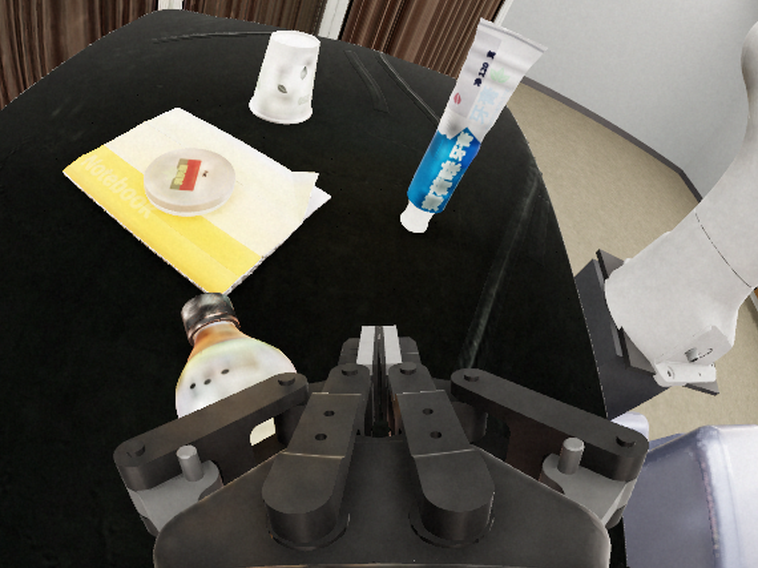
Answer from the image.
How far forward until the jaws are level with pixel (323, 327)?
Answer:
11.3 cm.
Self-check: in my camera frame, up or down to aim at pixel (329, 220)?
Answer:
Up.
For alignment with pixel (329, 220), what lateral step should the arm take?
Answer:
4.4 cm left.
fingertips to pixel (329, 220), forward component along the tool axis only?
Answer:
19.6 cm.
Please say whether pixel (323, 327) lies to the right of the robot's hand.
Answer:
No.
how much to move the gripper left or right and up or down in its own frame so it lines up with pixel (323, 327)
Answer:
3.9 cm left, then 3.2 cm down.
